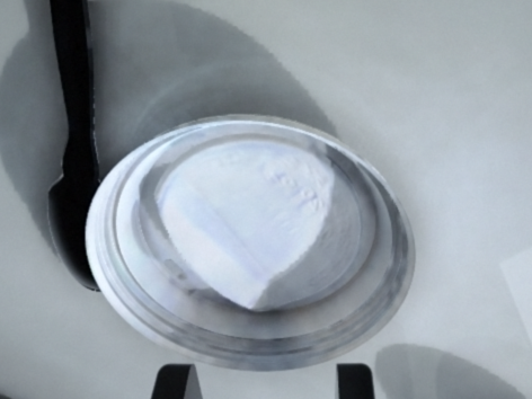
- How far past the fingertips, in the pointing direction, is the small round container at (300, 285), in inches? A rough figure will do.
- 3 inches
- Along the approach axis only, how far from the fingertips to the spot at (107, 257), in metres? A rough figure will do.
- 0.06 metres
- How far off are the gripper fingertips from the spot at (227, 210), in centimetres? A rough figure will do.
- 7 centimetres
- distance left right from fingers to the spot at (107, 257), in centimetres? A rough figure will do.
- 5 centimetres to the left
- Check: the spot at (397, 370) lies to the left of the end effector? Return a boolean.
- false
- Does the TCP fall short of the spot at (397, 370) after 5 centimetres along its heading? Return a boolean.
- true
